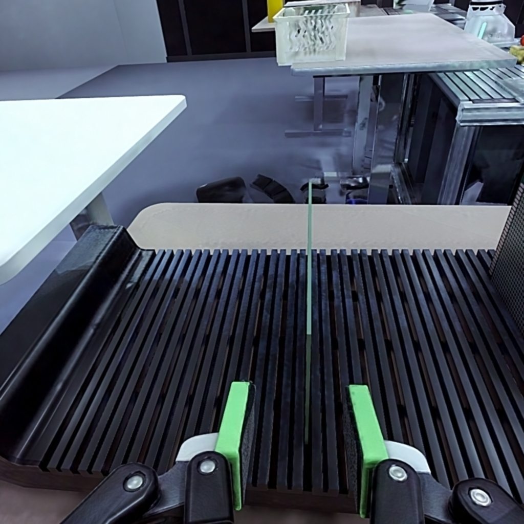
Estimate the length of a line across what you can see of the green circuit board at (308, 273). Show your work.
Real span ≈ 13.9 cm
Opposite edges: (307, 444), (310, 182)
Span in the image = sqrt((310 - 307)^2 + (444 - 182)^2) = 262 px
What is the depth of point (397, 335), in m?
0.231
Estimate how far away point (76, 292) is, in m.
0.249
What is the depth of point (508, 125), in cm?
125.5
